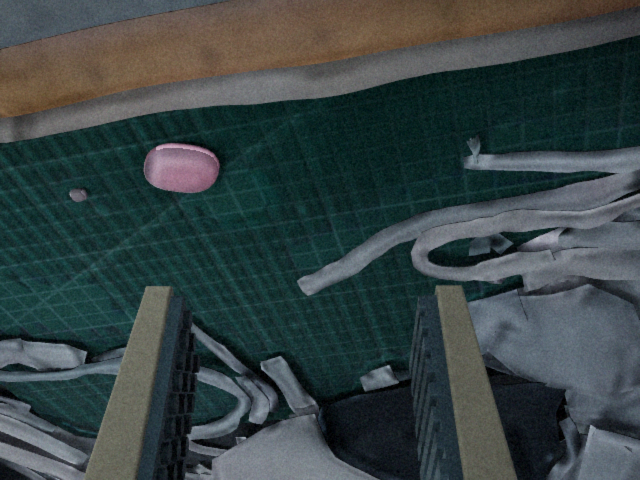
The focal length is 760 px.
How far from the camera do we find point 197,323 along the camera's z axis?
13.30 inches

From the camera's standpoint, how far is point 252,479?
37.5cm

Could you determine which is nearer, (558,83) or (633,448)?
(558,83)

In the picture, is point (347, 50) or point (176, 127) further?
point (176, 127)

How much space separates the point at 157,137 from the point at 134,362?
145 mm

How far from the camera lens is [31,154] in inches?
9.97

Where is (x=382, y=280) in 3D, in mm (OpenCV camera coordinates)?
(25, 17, 311)

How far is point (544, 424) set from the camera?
1.106 feet

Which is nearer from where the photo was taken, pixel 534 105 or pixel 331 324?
pixel 534 105

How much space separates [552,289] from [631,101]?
0.090m

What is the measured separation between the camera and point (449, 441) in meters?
0.105

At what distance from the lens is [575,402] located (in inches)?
13.19

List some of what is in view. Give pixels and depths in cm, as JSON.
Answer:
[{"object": "light grey strip", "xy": [21, 353], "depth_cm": 34.9}, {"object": "curved grey strip", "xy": [265, 393], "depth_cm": 38.1}]

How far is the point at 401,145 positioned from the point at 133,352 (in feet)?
0.503

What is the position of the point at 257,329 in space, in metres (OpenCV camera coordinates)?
(-0.028, 0.040, 0.342)

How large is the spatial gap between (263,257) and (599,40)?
14.7cm

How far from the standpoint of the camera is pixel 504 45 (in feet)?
0.692

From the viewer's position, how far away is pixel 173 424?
110 mm
